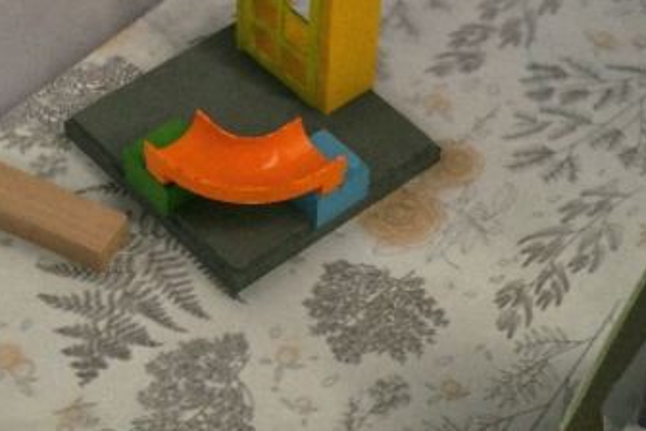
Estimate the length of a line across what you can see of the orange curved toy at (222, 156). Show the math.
True size ≈ 9.0 cm
Endpoints: (144, 151), (345, 166)
Size in pixels = √((345 - 144)² + (166 - 151)²) = 202 px
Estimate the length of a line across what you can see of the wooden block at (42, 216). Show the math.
True size ≈ 2.9 cm
Endpoints: (32, 242), (56, 185)
Size in pixels = √((56 - 32)² + (242 - 185)²) = 62 px
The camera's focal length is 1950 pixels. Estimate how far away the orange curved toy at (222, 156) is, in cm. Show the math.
Distance = focal length × true size / size in pixels = 1950 × 9.0 / 202 = 86.9 cm
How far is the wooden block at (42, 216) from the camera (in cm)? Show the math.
Distance = focal length × true size / size in pixels = 1950 × 2.9 / 62 = 91.2 cm
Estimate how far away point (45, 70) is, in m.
0.968
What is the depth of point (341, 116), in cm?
92.8
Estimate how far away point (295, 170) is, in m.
0.875
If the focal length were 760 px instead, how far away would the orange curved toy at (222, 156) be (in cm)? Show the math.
Distance = focal length × true size / size in pixels = 760 × 9.0 / 202 = 33.9 cm
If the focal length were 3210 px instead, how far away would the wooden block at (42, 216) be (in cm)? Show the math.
Distance = focal length × true size / size in pixels = 3210 × 2.9 / 62 = 150.1 cm
